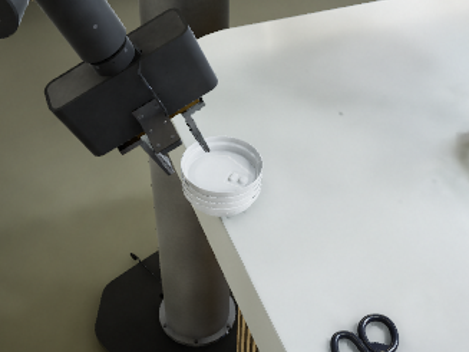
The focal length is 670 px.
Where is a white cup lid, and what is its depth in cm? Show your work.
Position in the image: (223, 171)
Opposite edges: (180, 167), (262, 167)
Apparent size = 262 − 180 = 82 px
Physical size ≈ 9.3 cm
Distance from the camera = focal length × physical size / apparent size = 670 × 9.3 / 82 = 76.0 cm
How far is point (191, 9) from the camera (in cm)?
108.7
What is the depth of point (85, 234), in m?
2.101
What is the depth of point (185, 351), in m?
1.788
